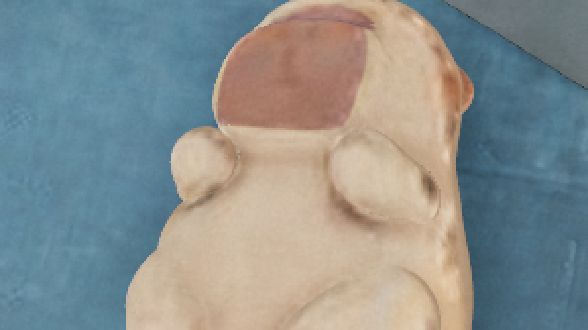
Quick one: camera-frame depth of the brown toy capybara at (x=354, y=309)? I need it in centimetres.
43.8
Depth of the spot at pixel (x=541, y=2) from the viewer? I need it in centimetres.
60.7
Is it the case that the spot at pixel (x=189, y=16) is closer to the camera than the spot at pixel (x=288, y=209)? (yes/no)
no
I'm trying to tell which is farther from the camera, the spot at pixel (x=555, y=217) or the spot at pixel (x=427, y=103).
spot at pixel (x=555, y=217)
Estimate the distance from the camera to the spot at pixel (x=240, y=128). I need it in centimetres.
48.4
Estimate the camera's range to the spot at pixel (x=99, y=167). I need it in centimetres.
61.3
